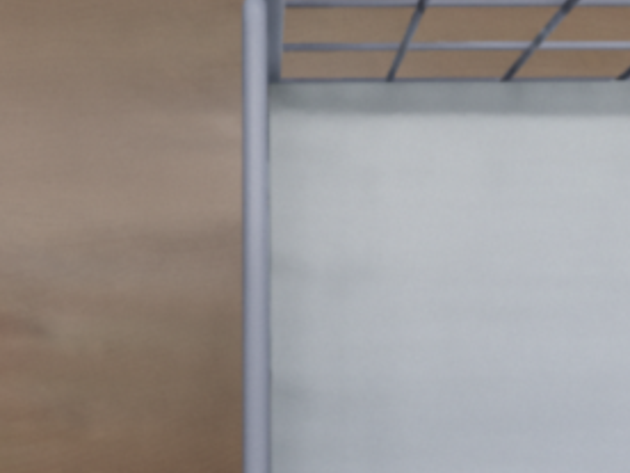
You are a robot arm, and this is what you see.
Q1. Measured from the camera, is point (x=295, y=453) farther than point (x=39, y=62)?
A1. no

Q2. Estimate the camera's range to point (x=144, y=69). Report lengths in centimeters. Leave out the unit.
A2. 42.0

Q3. How far is point (x=407, y=243) from where the picture was taken (centimeters)? Leave out the unit.
A3. 20.8

Q4. How far from the camera would you say point (x=375, y=419) is (centimeters)? Leave out the unit.
A4. 20.3

Q5. How far off is point (x=446, y=417) from whoever took this picture (centimeters)? Leave out the unit.
A5. 20.4

Q6. How far is point (x=39, y=62) from point (x=375, y=419) (centimeters)? Leave out the unit.
A6. 27.2

Q7. From where this photo was taken, how far away is point (x=391, y=161) (centimeters)? Leave out the unit.
A7. 21.0

